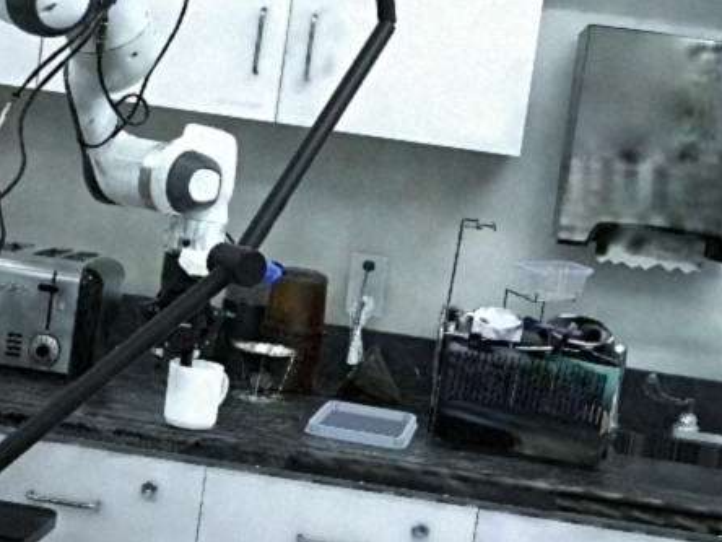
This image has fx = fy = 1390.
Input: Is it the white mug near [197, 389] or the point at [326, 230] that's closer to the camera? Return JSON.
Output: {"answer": "white mug near [197, 389]"}
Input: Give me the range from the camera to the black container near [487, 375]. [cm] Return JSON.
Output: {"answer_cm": 210}
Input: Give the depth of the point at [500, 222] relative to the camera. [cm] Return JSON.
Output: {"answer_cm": 258}
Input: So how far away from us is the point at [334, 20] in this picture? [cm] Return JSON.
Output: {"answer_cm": 224}
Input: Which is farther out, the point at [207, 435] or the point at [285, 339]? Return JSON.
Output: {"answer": "point at [285, 339]"}
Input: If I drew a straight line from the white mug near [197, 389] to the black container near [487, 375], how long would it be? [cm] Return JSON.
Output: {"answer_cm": 44}
